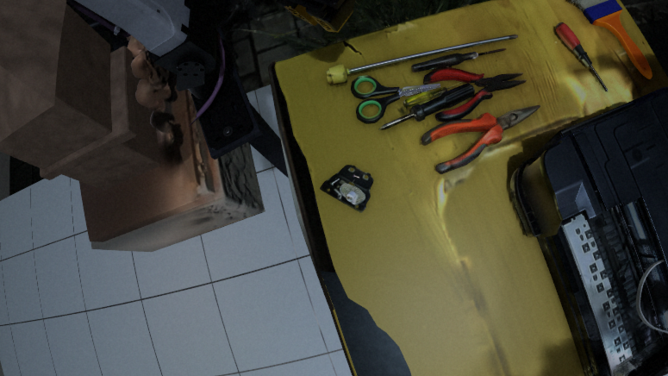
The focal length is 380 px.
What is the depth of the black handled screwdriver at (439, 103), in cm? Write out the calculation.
Physical span ~ 14.0 cm
Edges: (380, 130), (474, 88)
Span in pixels = sqrt((474 - 380)**2 + (130 - 88)**2) = 103 px
Depth = focal length * physical span / span in pixels = 380 * 14.0 / 103 = 51.7 cm
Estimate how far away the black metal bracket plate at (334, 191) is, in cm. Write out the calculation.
Physical span ~ 5.5 cm
Edges: (333, 175), (370, 196)
Span in pixels = sqrt((370 - 333)**2 + (196 - 175)**2) = 43 px
Depth = focal length * physical span / span in pixels = 380 * 5.5 / 43 = 48.6 cm
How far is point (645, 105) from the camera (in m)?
0.39
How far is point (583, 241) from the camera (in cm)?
40.4
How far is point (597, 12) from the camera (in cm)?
55.0
